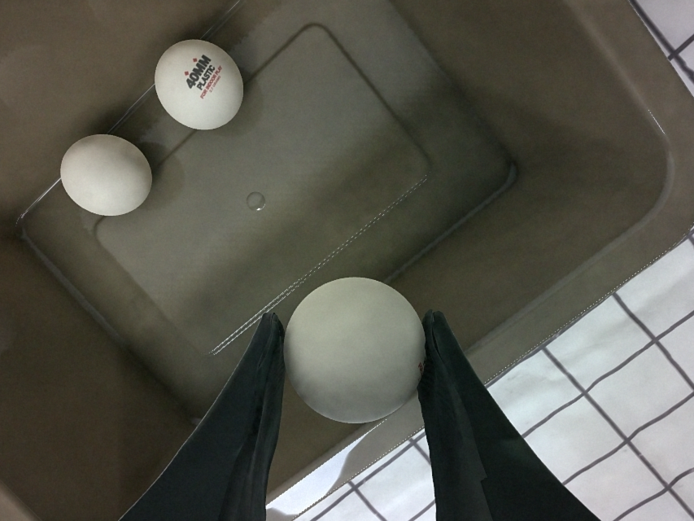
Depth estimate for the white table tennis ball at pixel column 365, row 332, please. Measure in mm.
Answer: The white table tennis ball at pixel column 365, row 332 sits about 106 millimeters away.
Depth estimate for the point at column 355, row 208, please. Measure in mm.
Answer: The point at column 355, row 208 sits about 237 millimeters away.
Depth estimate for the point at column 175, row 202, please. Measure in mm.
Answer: The point at column 175, row 202 sits about 243 millimeters away.
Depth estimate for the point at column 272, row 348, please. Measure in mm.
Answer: The point at column 272, row 348 sits about 112 millimeters away.
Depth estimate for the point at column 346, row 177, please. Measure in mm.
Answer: The point at column 346, row 177 sits about 234 millimeters away.
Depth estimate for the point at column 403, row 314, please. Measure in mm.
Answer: The point at column 403, row 314 sits about 113 millimeters away.
